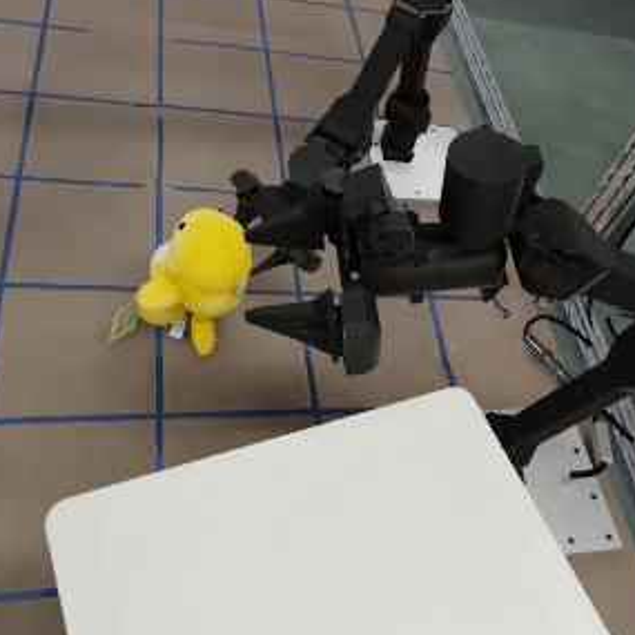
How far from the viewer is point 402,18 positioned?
3.132 ft

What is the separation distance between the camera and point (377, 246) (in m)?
0.46

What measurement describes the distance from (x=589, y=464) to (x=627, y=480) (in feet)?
1.48

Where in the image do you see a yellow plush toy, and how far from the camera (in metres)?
(186, 272), 0.882 metres

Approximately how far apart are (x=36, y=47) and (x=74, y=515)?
1289 millimetres

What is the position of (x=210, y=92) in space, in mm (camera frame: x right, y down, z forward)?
(-226, -476, 1428)

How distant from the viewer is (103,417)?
0.92 m

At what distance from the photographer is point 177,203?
1209mm

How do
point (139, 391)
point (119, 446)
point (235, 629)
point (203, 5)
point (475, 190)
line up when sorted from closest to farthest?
point (235, 629) → point (475, 190) → point (119, 446) → point (139, 391) → point (203, 5)

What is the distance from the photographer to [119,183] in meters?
1.21

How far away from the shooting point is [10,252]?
1073mm

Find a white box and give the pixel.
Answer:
(419, 609)

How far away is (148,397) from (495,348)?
0.61 metres

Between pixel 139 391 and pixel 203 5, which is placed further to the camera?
pixel 203 5

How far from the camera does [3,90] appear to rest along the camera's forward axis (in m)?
1.31

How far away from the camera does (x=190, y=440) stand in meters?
0.92

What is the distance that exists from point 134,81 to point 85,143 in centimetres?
22.4

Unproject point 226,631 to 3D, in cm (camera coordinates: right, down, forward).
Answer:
(-5.6, 19.4, 37.5)

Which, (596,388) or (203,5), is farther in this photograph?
(203,5)
